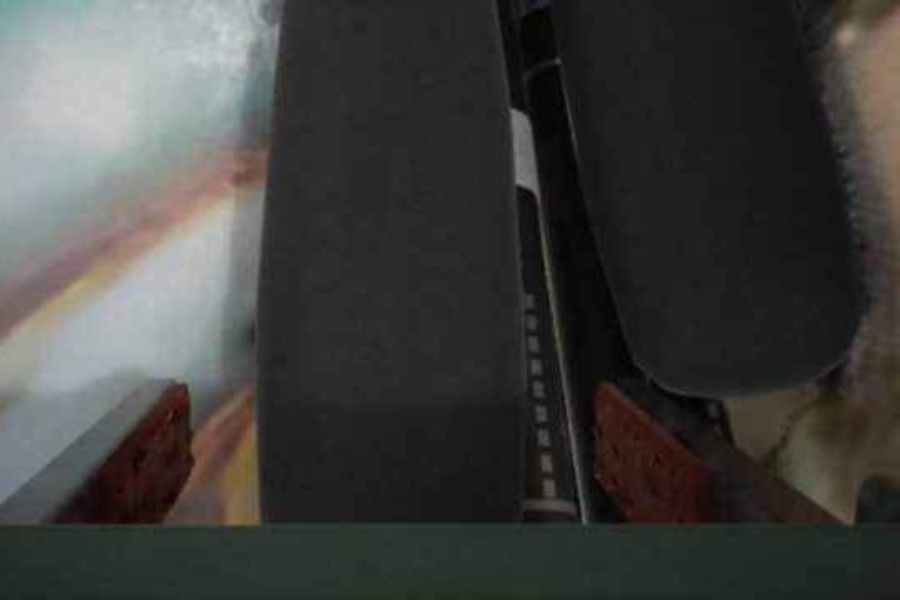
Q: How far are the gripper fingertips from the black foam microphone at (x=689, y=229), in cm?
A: Estimated at 7.2 cm.
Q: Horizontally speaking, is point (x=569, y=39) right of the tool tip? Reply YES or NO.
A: YES
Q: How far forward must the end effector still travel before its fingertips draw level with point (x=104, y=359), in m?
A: It's 0.035 m.
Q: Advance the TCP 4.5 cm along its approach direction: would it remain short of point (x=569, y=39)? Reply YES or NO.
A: YES
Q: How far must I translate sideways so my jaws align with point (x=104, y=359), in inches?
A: From here, 2.4 in left.
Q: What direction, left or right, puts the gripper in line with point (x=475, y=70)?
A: Right, as far as I can tell.
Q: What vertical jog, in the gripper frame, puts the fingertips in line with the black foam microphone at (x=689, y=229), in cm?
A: The gripper should go 3.3 cm up.
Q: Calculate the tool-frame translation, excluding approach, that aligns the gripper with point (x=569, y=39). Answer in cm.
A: The alignment correction needed for point (x=569, y=39) in gripper coordinates is 4.7 cm right and 7.7 cm up.
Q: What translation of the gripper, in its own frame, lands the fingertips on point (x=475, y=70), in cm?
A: Move the gripper 1.8 cm right, 6.5 cm up and 4.0 cm forward.
